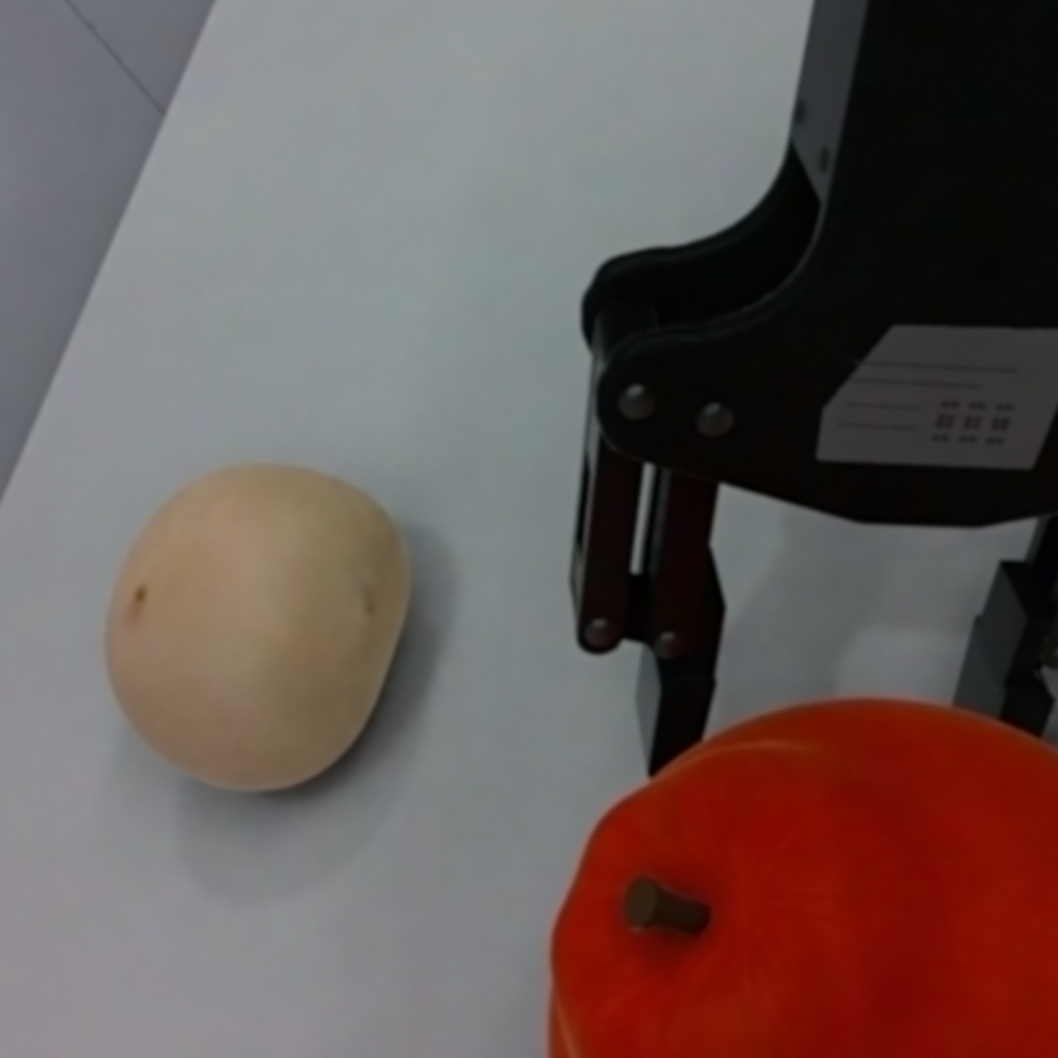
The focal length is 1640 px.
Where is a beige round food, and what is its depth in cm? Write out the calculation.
Position in the image: (280, 553)
Edge pixels: (199, 780), (304, 466)
Size in pixels = √((304 - 199)² + (780 - 466)²) = 331 px
Physical size ≈ 6.1 cm
Depth = focal length × physical size / size in pixels = 1640 × 6.1 / 331 = 30.2 cm
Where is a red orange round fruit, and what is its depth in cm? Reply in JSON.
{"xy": [839, 988], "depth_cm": 17.3}
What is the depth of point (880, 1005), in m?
0.174
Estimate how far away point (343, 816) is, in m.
0.314
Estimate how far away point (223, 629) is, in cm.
28.7
